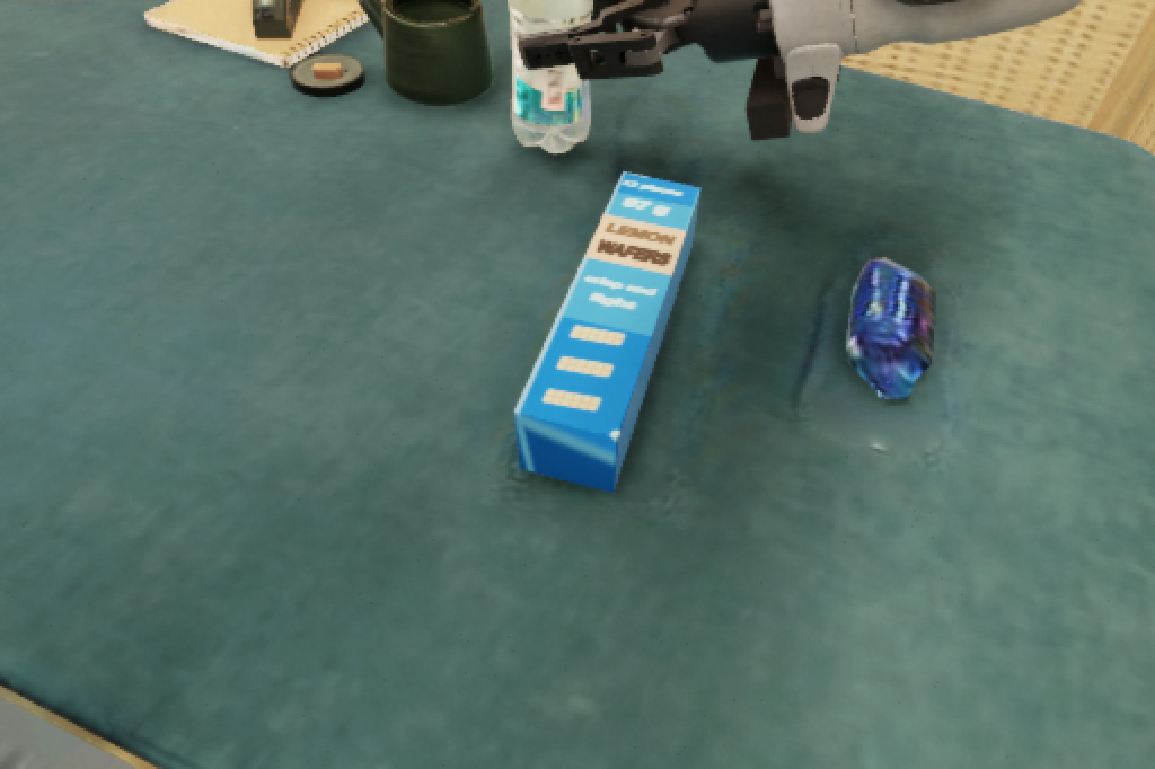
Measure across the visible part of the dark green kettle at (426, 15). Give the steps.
Actual size ≈ 10.2 cm
Edges: (363, 10), (484, 21)
Apparent size = √((484 - 363)² + (21 - 10)²) = 121 px
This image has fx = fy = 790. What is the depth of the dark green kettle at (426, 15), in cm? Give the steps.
Depth = focal length × actual size / apparent size = 790 × 10.2 / 121 = 66.6 cm
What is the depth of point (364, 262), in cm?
50.5
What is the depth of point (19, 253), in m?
0.484
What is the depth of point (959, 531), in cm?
40.2
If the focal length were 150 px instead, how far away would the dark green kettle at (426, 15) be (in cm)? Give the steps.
Depth = focal length × actual size / apparent size = 150 × 10.2 / 121 = 12.6 cm
